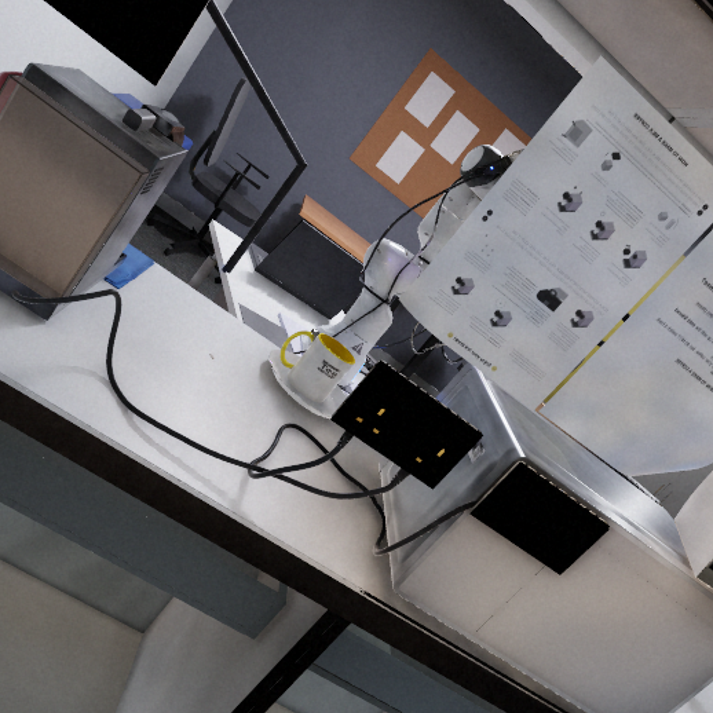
**does the mug seen at [314, 362] sit further than 70 cm away from the lens
Answer yes or no.**
Yes.

**What's the depth of the socket seen at [403, 406] in this frame? [centimeters] Just the number.**
69.2

**Is the point at [398, 578] more in the foreground than the point at [326, 690]? Answer yes or no.**
Yes.

**The point at [420, 430] is it farther from camera than the point at [399, 704]? Answer yes or no.**
No.

**Range to the power cord seen at [227, 460]? [centimeters] Just the number.**
78.1

**Is the point at [36, 666] more than 200 cm from where the picture was taken? Answer yes or no.**
No.

**From this vantage point, how far off is the point at [300, 533]? [centimeters] Just the number.**
80.4

